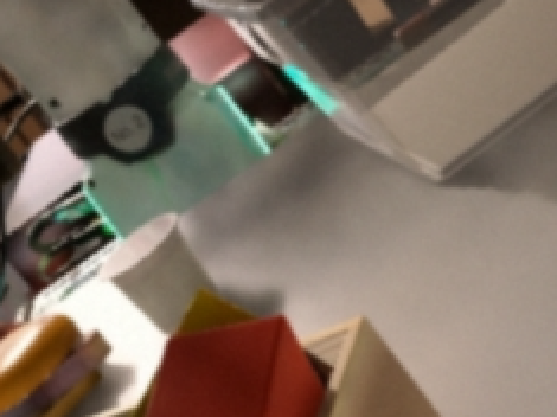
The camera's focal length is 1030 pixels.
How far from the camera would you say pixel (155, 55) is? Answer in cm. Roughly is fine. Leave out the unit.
81

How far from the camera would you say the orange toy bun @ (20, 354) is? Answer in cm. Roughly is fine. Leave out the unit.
51

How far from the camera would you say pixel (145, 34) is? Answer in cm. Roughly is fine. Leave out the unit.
81

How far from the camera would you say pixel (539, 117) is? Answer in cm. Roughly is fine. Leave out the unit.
45

